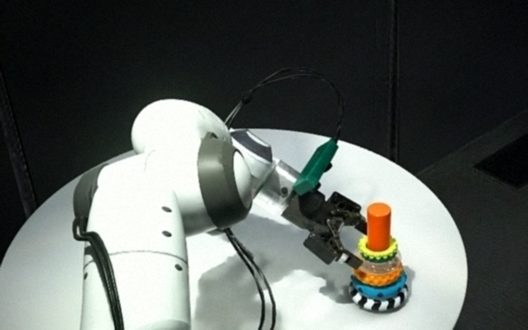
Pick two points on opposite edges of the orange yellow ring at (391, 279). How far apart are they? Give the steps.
Actual size ≈ 7.8 cm
Edges: (357, 278), (401, 273)
Size in the image = √((401 − 357)² + (278 − 273)²) = 44 px
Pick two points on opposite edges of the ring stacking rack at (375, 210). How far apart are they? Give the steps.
Actual size ≈ 8.6 cm
Edges: (379, 202), (379, 251)
Size in the image = 251 − 202 = 49 px
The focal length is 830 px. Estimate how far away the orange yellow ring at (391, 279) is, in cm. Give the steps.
Depth = focal length × actual size / size in the image = 830 × 7.8 / 44 = 147.1 cm
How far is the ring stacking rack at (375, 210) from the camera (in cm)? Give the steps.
Depth = focal length × actual size / size in the image = 830 × 8.6 / 49 = 145.7 cm
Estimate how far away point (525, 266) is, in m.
3.118
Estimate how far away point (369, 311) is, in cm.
148.0
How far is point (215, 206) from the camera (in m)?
0.939
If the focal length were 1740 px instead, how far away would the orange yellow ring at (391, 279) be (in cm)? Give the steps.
Depth = focal length × actual size / size in the image = 1740 × 7.8 / 44 = 308.5 cm
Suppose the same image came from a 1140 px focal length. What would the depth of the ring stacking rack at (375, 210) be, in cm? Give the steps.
Depth = focal length × actual size / size in the image = 1140 × 8.6 / 49 = 200.1 cm
